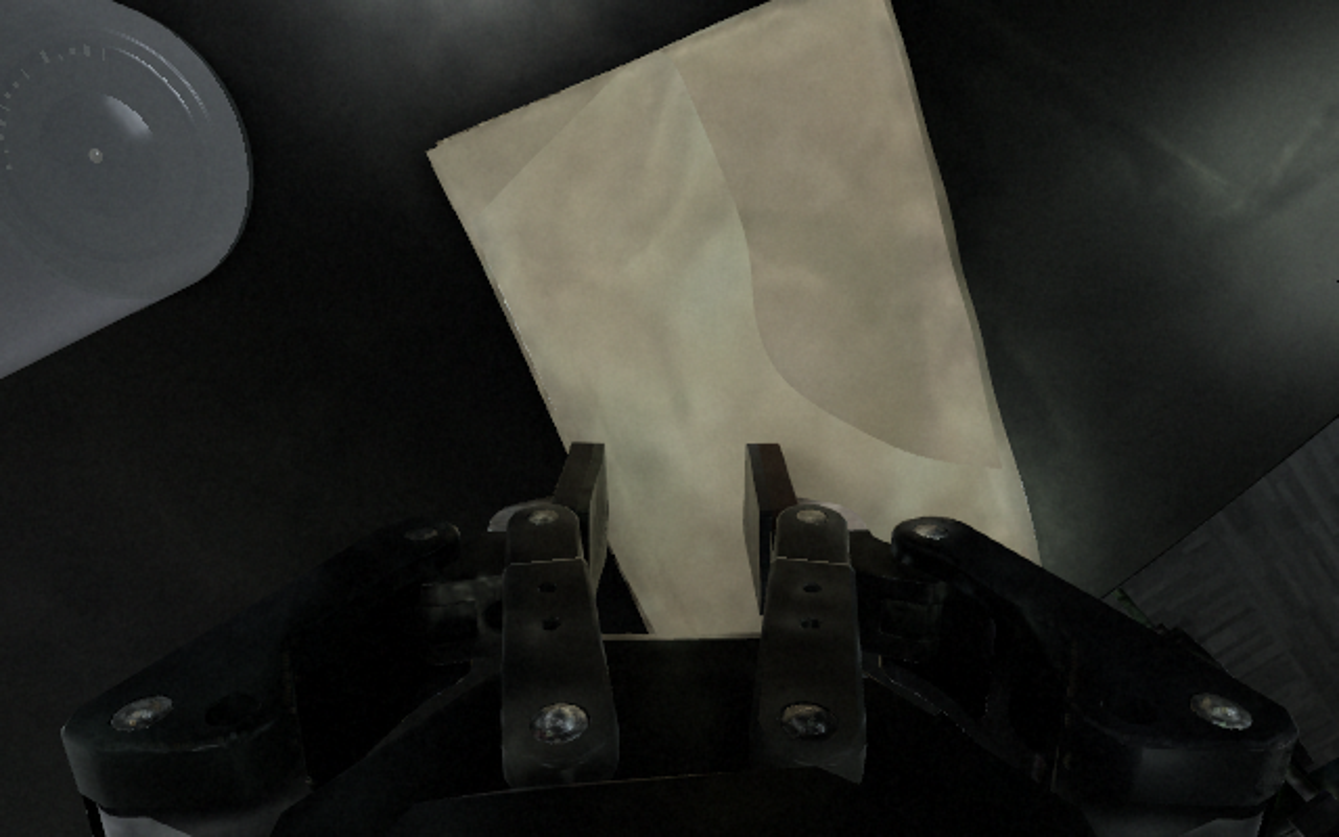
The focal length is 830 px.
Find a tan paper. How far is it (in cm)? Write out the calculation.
Location: (837, 70)
Edges: (766, 8), (921, 456)
Size in pixels = sqrt((921 - 766)^2 + (456 - 8)^2) = 474 px
Physical size: about 11.3 cm
Distance from the camera = focal length * physical size / size in pixels = 830 * 11.3 / 474 = 19.8 cm
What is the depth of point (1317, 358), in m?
0.210
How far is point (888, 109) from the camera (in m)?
0.183
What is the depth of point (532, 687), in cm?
9.0
